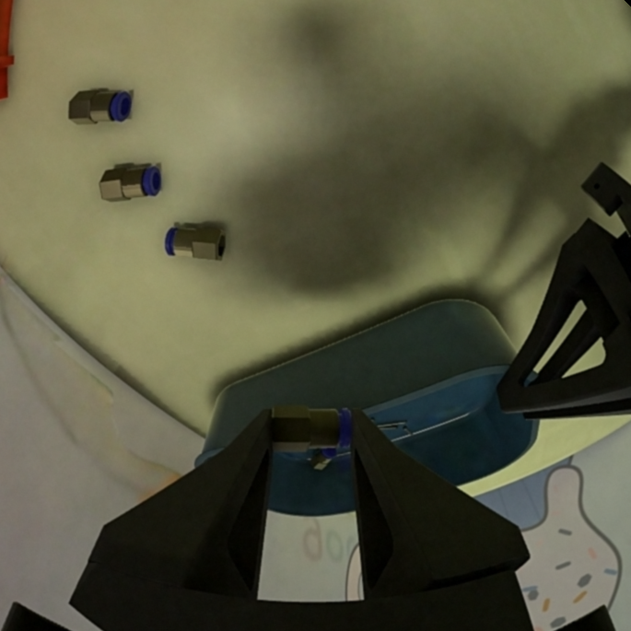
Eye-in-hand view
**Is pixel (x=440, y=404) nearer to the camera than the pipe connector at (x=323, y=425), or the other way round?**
the pipe connector at (x=323, y=425)

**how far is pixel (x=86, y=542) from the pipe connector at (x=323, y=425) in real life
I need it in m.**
approximately 0.183 m

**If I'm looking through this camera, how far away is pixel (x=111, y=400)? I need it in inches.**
approximately 7.9 in

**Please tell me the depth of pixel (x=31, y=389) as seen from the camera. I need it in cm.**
approximately 14.6 cm

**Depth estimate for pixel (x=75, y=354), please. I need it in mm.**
approximately 195 mm

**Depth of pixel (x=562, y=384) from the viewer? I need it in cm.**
approximately 9.2 cm

